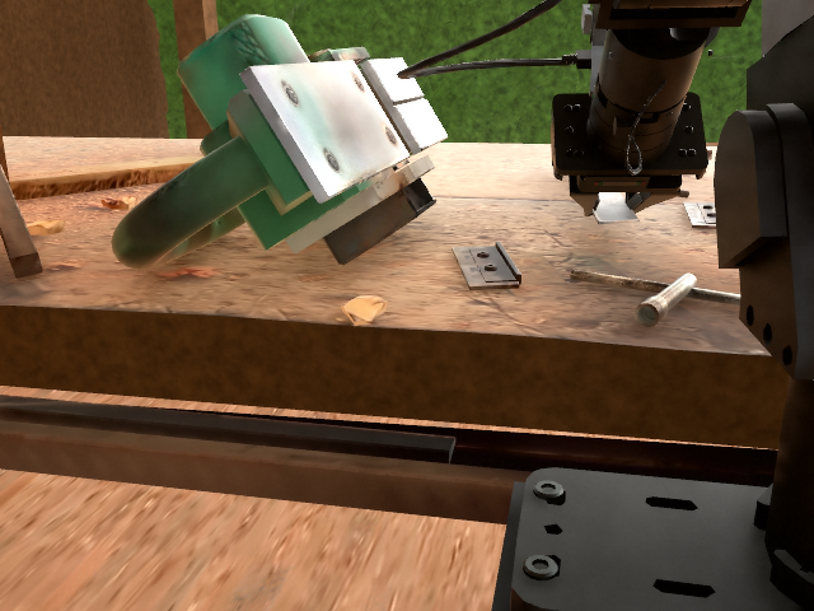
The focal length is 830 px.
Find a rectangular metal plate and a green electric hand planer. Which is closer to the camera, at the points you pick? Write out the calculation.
Rectangular metal plate: pixel (482, 265), depth ≈ 56.9 cm
Green electric hand planer: pixel (275, 168), depth ≈ 45.8 cm
Compare the depths: 45.8 < 56.9
Answer: green electric hand planer
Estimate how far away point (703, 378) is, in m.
0.45
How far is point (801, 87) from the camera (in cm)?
20.4
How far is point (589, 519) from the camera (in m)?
0.25
